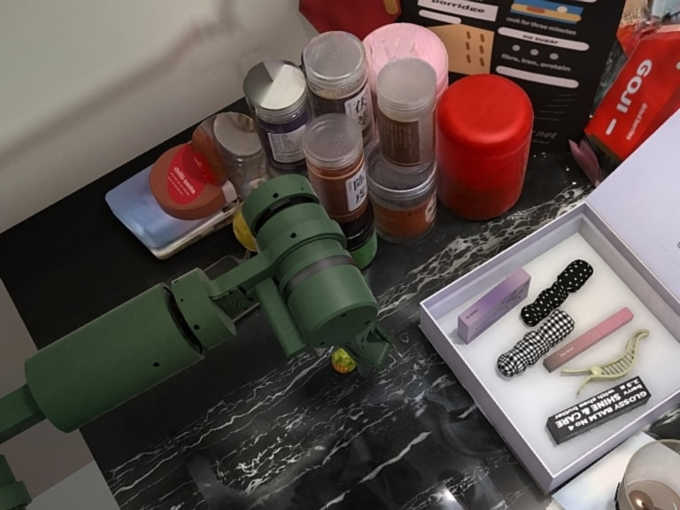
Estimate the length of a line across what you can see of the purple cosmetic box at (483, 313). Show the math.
True span ≈ 10.2 cm
Endpoints: (457, 335), (530, 276)
Span in pixels = √((530 − 457)² + (335 − 276)²) = 94 px
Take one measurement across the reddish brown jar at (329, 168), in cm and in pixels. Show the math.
True span ≈ 5.8 cm
Endpoints: (308, 171), (364, 165)
Span in pixels = √((364 − 308)² + (171 − 165)²) = 56 px
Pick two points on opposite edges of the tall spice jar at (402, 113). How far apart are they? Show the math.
True span ≈ 5.9 cm
Endpoints: (378, 113), (436, 113)
Span in pixels = 436 − 378 = 58 px
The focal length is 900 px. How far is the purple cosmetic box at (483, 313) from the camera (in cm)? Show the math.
Distance from the camera = focal length × true span / span in pixels = 900 × 10.2 / 94 = 97.7 cm
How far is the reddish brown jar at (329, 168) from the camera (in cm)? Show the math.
Distance from the camera = focal length × true span / span in pixels = 900 × 5.8 / 56 = 93.2 cm
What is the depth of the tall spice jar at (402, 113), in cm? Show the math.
Distance from the camera = focal length × true span / span in pixels = 900 × 5.9 / 58 = 91.6 cm
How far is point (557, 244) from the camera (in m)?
1.04
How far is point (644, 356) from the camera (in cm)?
96.6
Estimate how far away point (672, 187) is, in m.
0.95
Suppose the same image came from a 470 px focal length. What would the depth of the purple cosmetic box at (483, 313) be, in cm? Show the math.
Distance from the camera = focal length × true span / span in pixels = 470 × 10.2 / 94 = 51.0 cm
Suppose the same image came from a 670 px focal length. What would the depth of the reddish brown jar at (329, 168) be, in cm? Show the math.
Distance from the camera = focal length × true span / span in pixels = 670 × 5.8 / 56 = 69.4 cm
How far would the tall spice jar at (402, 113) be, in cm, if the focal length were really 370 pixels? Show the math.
Distance from the camera = focal length × true span / span in pixels = 370 × 5.9 / 58 = 37.6 cm
